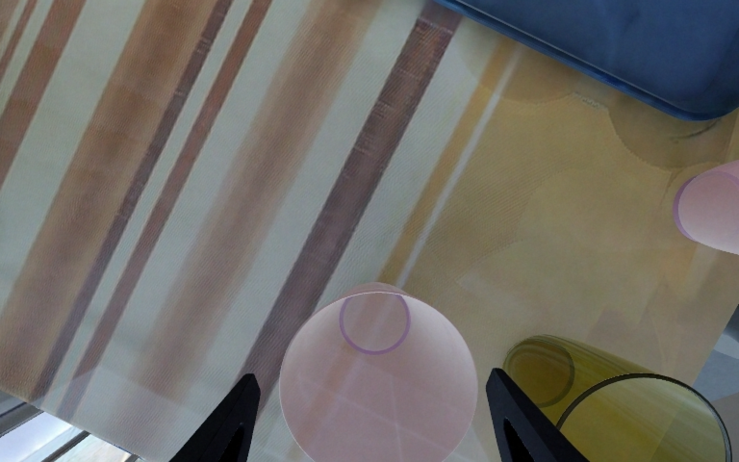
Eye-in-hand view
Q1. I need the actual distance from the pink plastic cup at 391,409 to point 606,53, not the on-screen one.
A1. approx. 9.3 in

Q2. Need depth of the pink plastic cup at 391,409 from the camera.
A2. approx. 5.5 in

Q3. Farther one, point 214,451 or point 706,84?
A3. point 706,84

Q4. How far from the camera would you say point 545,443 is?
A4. approx. 3.0 in

